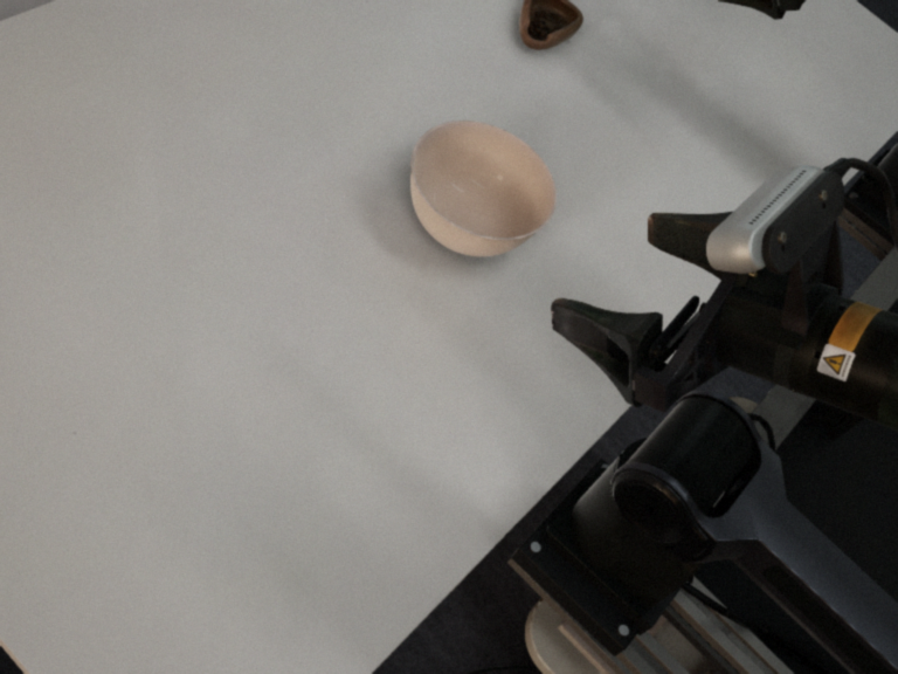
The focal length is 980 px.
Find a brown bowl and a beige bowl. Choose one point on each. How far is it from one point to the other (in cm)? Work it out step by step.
Brown bowl: pixel (559, 8), depth ~ 121.1 cm
Beige bowl: pixel (476, 203), depth ~ 101.0 cm
Gap in the image plane ~ 28.9 cm
Depth gap = 121.1 - 101.0 = 20.1 cm
Total distance = sqrt(gap in the image plane**2 + depth gap**2) = sqrt(28.9**2 + 20.1**2) = 35.2 cm
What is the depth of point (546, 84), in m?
1.15
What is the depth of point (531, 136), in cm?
109.5
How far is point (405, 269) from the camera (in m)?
0.94
